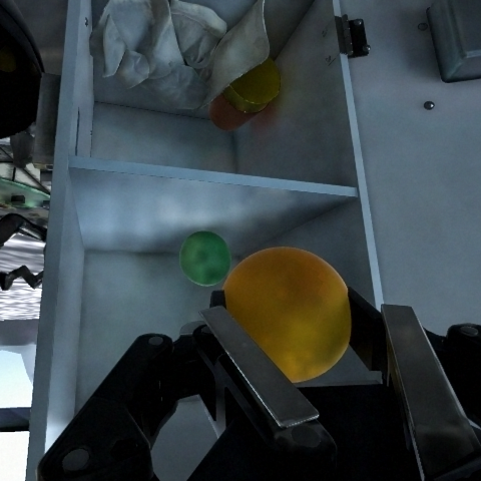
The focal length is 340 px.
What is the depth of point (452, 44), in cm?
29.8
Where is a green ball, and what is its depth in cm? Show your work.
Position in the image: (204, 264)
Edges: (186, 239), (224, 277)
Size in pixels = √((224 − 186)² + (277 − 239)²) = 54 px
Physical size ≈ 6.0 cm
Distance = focal length × physical size / size in pixels = 340 × 6.0 / 54 = 37.8 cm
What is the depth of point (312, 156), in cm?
36.7
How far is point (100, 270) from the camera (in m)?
0.478
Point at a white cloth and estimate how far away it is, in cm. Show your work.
Position in the image: (186, 42)
Edges: (92, 56), (268, 56)
Size in pixels = 268 − 92 = 176 px
Physical size ≈ 20.4 cm
Distance = focal length × physical size / size in pixels = 340 × 20.4 / 176 = 39.4 cm
